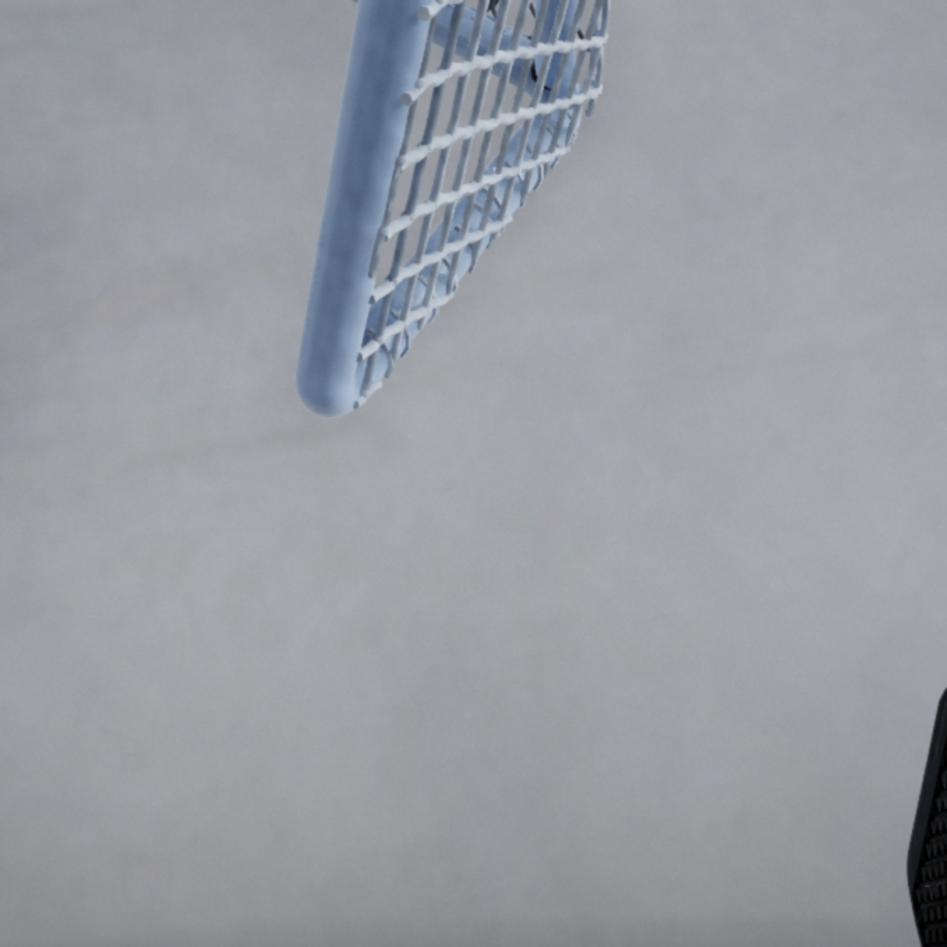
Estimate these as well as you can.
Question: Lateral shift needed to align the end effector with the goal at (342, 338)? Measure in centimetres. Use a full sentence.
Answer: Laterally, the goal at (342, 338) lies away from the gripper tips by 1.5 cm to the left.

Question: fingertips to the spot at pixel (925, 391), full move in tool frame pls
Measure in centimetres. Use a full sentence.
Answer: In the end effector's own frame, reaching the spot at pixel (925, 391) takes a move of 9.1 cm to the right, 2.7 cm down and 16.8 cm forward.

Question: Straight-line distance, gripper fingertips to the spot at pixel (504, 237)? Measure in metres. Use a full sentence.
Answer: From the fingertips, the distance to the spot at pixel (504, 237) comes to 0.188 m.

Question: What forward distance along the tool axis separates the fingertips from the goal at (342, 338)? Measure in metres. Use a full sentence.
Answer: The goal at (342, 338) lies ahead of the gripper tips, along the gripper axis, by 0.076 m.

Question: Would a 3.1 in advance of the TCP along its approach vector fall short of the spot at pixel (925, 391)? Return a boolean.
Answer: True

